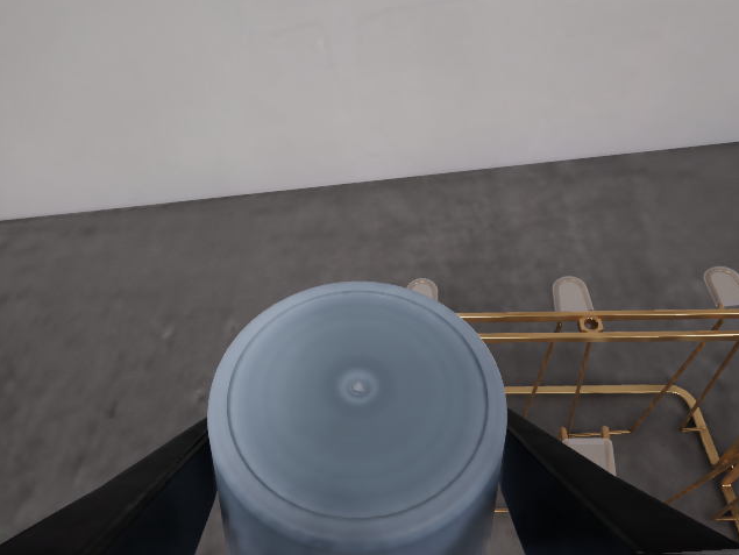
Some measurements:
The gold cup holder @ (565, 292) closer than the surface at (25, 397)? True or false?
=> True
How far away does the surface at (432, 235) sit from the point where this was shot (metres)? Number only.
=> 0.520
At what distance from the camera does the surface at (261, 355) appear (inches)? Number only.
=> 4.0
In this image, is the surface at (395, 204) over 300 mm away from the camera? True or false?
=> True
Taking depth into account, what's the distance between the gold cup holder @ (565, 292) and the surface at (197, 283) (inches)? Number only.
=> 14.9
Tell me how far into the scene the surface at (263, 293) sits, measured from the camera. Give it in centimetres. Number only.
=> 50.0
